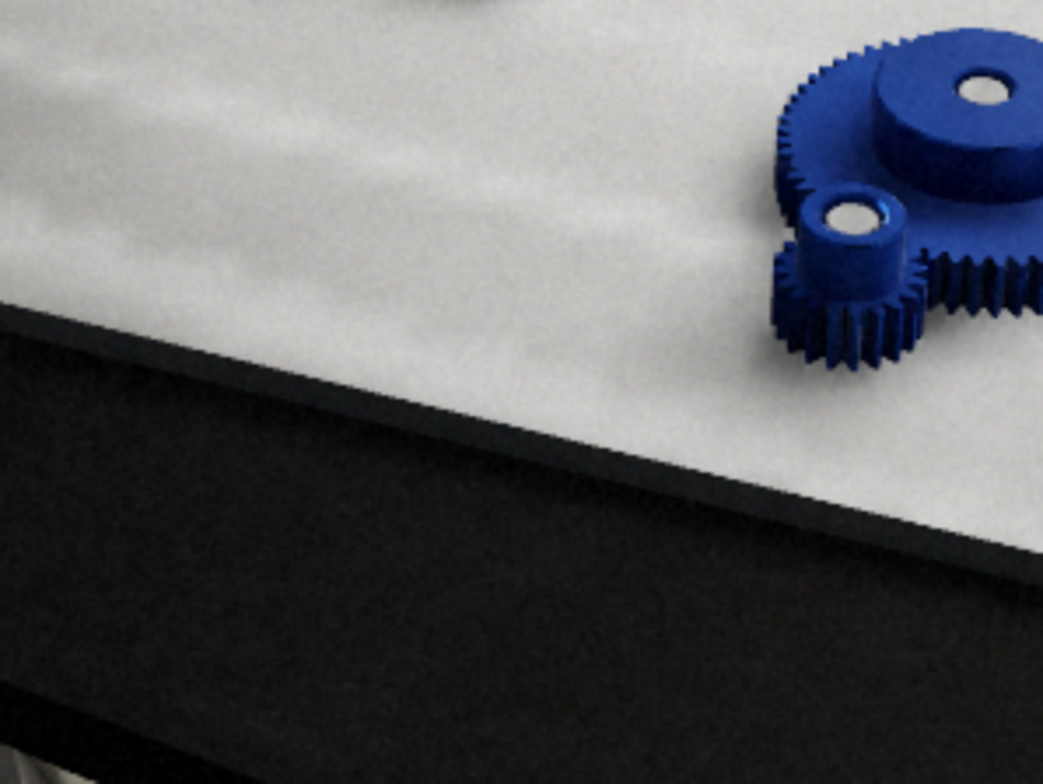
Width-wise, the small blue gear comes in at 22 mm.
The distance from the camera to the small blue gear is 344 mm.
